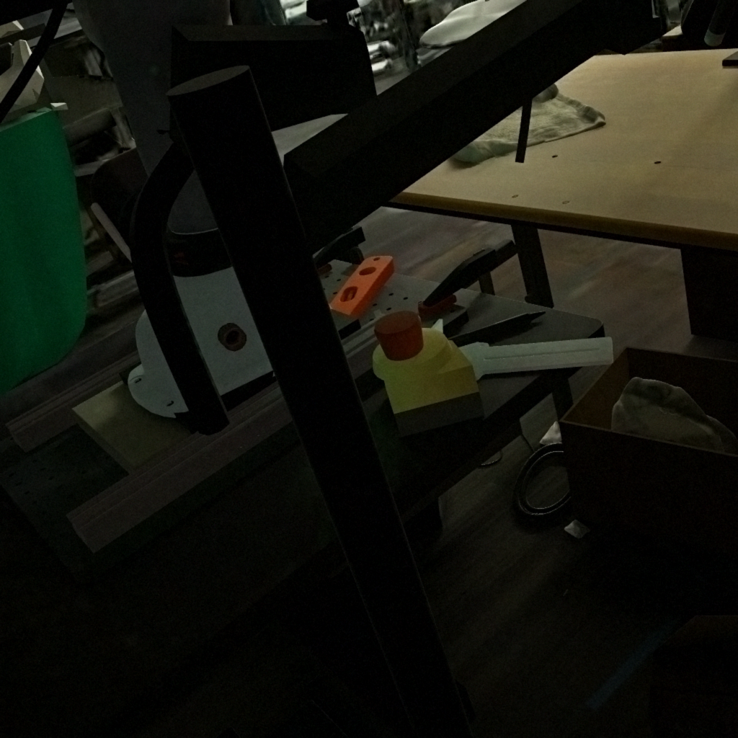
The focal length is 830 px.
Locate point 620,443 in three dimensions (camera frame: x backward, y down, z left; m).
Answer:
(-1.571, 0.141, -0.474)

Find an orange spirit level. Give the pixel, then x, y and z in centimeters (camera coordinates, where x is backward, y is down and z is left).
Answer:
[370, 268], at (-98.7, -11.9, -0.1)

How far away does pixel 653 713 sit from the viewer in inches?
46.25

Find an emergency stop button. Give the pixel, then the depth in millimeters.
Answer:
(420, 377), 699 millimeters

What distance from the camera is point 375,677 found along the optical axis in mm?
547

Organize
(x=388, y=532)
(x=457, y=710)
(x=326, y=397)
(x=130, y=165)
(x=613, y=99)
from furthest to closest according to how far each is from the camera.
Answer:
(x=613, y=99) > (x=130, y=165) > (x=457, y=710) > (x=388, y=532) > (x=326, y=397)

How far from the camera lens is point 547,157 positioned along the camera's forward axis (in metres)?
1.132

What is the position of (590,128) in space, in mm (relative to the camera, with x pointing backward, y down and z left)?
(-1179, -340, -313)

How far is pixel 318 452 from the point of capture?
1.288 feet

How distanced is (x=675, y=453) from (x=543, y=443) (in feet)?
1.619

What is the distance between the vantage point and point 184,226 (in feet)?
2.533

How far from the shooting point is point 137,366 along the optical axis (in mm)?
884

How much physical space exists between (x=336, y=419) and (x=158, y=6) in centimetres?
39.0

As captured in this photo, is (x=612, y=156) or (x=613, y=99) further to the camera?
(x=613, y=99)

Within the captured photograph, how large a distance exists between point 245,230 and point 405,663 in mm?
263

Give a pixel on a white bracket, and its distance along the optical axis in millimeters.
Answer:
[573, 352], 758 millimeters

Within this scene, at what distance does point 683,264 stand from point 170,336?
1812mm

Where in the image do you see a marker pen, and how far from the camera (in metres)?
(717,27), 0.819 metres

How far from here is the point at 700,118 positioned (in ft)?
3.608

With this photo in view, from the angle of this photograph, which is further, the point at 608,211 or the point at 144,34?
the point at 608,211

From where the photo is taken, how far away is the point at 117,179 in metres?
1.016
